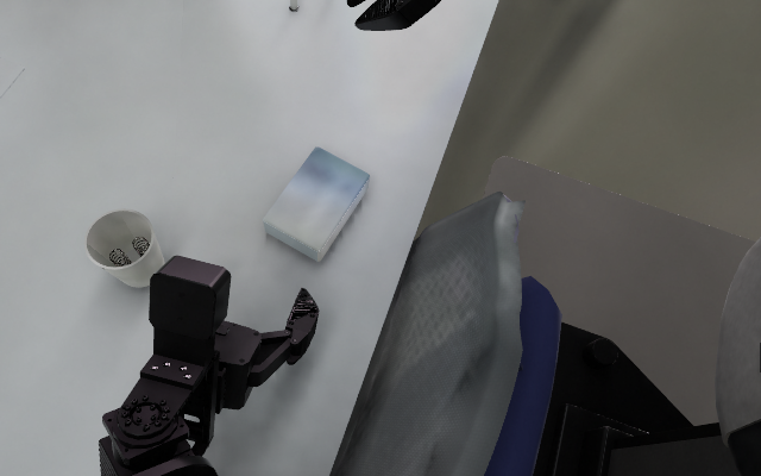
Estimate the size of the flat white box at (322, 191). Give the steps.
Actual size: about 12.6 cm
Opposite edges: (288, 245), (343, 160)
Apparent size = sqrt((343 - 288)^2 + (245 - 160)^2) = 101 px
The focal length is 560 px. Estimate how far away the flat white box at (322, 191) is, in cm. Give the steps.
Depth = focal length * actual size / apparent size = 560 * 12.6 / 101 = 69.9 cm
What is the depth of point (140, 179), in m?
0.698
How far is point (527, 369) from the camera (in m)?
0.514
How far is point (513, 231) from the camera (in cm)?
54.5
